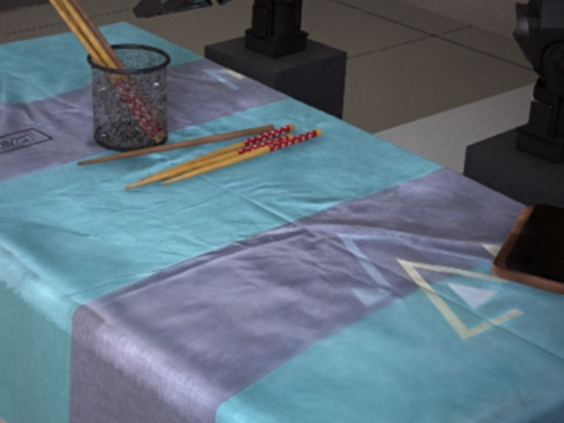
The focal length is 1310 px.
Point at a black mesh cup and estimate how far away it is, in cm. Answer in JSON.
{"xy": [119, 140], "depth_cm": 145.7}
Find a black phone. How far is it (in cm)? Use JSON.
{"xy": [547, 253], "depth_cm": 123.2}
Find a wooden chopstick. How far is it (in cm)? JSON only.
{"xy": [101, 51], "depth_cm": 144.1}
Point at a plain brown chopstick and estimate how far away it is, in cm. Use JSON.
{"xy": [250, 131], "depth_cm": 151.3}
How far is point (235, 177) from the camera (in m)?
1.411
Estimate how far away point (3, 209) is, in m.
1.322
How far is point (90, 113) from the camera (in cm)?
155.9
